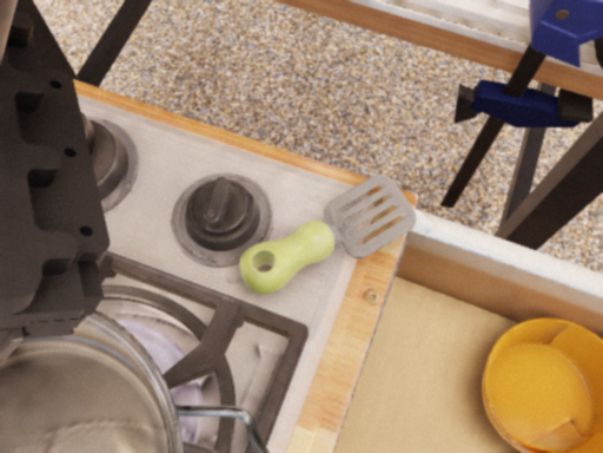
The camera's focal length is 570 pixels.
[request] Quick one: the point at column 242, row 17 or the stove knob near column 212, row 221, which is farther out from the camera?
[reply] the point at column 242, row 17
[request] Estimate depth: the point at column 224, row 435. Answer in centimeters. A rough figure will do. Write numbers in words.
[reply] twenty-three centimetres
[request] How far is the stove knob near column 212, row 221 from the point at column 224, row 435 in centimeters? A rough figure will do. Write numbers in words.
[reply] nine centimetres
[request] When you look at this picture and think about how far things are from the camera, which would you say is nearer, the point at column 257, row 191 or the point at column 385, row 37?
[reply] the point at column 257, row 191
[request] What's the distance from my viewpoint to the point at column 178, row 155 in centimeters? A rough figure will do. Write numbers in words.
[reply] twenty-nine centimetres
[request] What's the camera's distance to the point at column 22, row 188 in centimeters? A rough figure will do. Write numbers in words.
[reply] ten centimetres
